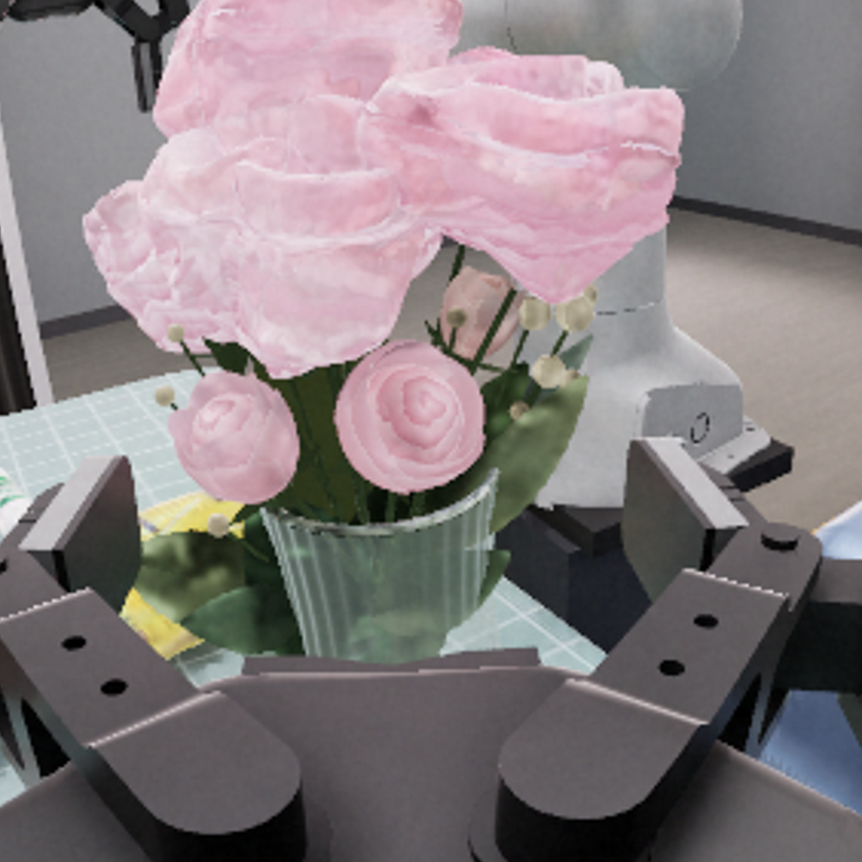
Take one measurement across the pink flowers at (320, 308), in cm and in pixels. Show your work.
Real span ≈ 13.2 cm
Edge pixels: (97, 201), (574, 430)
Span in pixels = √((574 − 97)² + (430 − 201)²) = 529 px
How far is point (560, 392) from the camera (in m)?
0.214
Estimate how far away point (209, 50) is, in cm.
16.8
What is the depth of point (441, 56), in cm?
19.1
